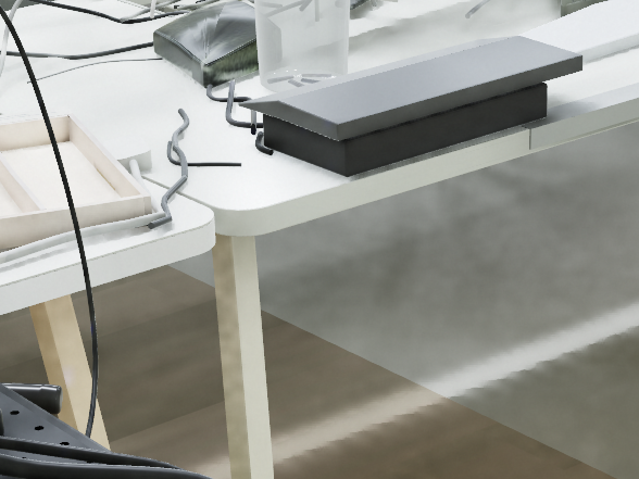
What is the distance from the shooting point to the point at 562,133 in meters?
1.91

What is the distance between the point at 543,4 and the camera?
7.551 ft

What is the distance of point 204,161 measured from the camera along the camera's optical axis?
5.983ft

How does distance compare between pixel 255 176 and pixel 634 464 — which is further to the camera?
pixel 634 464

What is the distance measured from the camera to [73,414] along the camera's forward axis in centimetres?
179.4

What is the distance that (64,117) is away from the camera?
1878mm

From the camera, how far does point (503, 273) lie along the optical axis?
345.0 centimetres

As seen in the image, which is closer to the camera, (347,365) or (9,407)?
(9,407)

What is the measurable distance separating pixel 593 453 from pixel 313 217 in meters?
1.19

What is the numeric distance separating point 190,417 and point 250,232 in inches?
50.55

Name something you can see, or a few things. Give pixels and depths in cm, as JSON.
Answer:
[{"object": "dark grey box", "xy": [493, 115], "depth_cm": 185.9}, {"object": "white slab", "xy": [591, 24], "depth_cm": 216.1}, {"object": "clear plastic container", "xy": [305, 42], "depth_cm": 197.6}, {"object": "dark grey slab", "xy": [371, 111], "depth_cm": 177.6}]

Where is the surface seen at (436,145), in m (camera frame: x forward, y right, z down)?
(1.822, 0.106, -0.086)

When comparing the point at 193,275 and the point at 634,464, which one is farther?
the point at 193,275

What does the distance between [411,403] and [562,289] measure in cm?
50.5

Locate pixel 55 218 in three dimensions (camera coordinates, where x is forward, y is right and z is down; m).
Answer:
(1.638, -0.218, -0.017)

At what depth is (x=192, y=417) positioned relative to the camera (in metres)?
2.96

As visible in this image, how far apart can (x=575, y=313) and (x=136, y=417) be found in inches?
30.52

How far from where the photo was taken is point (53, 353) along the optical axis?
5.848ft
